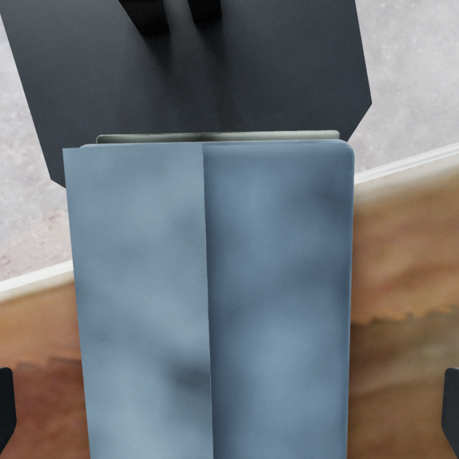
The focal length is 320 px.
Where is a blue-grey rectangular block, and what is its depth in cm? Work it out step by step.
Position in the image: (202, 313)
Edge pixels: (75, 294), (350, 294)
Span in pixels = 350 - 75 = 275 px
True span ≈ 5.0 cm
Distance = focal length × true span / span in pixels = 320 × 5.0 / 275 = 5.8 cm
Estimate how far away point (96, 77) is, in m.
0.57
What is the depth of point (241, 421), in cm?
6.3
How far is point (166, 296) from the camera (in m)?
0.06
